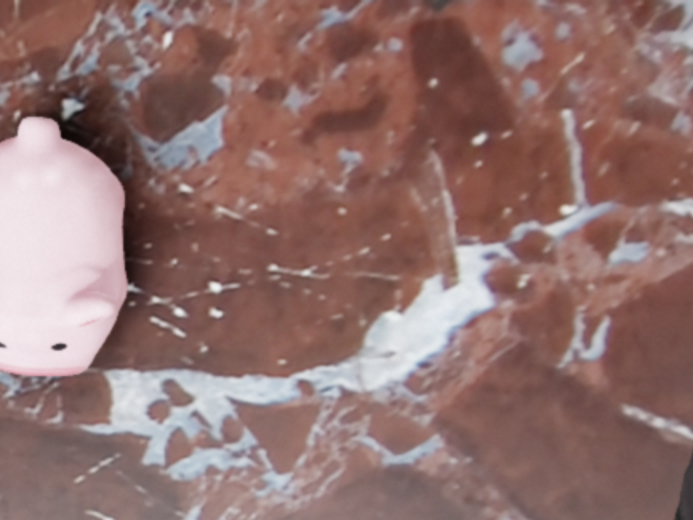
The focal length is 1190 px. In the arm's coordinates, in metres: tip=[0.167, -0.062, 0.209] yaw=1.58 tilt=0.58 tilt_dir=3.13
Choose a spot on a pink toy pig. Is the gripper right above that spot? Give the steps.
Pink toy pig: at (7, 276)
Going straight down, the gripper lands at: (347, 327)
Offset right in the image ≈ -0.063 m
Offset up in the image ≈ 0.013 m
Image right, in the arm's axes = (cos(yaw), sin(yaw)) = (cos(1.58), sin(1.58)) = (-0.009, 1.000)
Image up, in the arm's axes = (-sin(yaw), cos(yaw)) = (-1.000, -0.009)
Move = offset right × image right + offset up × image up = -0.063 × (-0.009, 1.000) + 0.013 × (-1.000, -0.009) = (-0.012, -0.063) m
Goal = tip + move = (0.167, -0.062) + (-0.012, -0.063) = (0.155, -0.125) m
Distance to move = √((-0.012)² + (-0.063)²) = 0.064 m
Lined up (within 0.02 m)? 0.064 ≥ 0.02, so no
